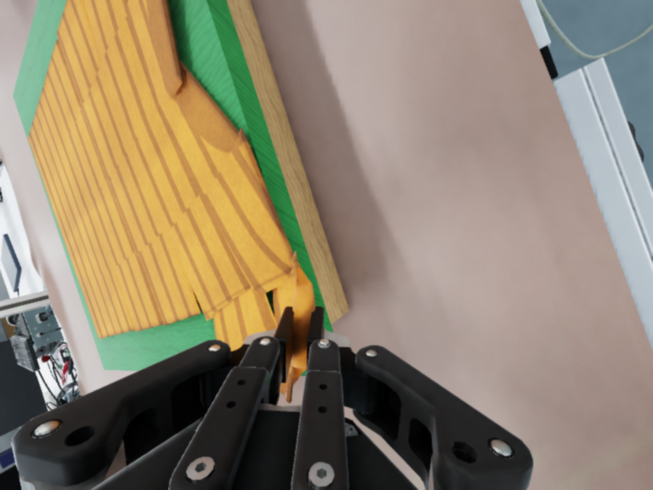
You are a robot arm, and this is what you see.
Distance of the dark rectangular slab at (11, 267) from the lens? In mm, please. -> 1071 mm
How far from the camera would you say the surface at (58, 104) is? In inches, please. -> 13.8 in
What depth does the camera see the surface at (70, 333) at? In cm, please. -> 80.5 cm
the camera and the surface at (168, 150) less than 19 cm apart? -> No
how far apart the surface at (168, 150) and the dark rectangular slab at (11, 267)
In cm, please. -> 133.9 cm
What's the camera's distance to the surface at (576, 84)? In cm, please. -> 15.8 cm
